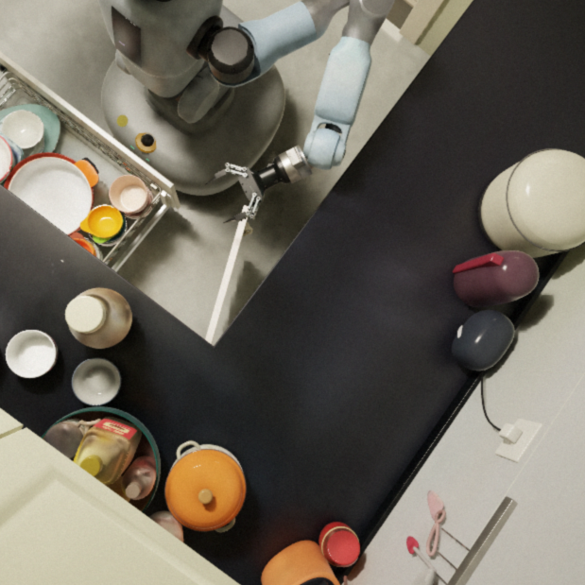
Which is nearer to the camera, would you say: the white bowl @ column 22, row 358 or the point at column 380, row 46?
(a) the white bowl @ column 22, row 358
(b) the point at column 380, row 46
a
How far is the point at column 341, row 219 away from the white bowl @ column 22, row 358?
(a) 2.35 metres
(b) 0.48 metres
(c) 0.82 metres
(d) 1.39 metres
c
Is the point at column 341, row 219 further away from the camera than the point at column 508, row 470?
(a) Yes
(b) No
a
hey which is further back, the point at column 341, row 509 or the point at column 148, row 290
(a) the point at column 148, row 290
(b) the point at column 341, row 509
a
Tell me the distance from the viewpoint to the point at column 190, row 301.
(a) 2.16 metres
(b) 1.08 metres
a
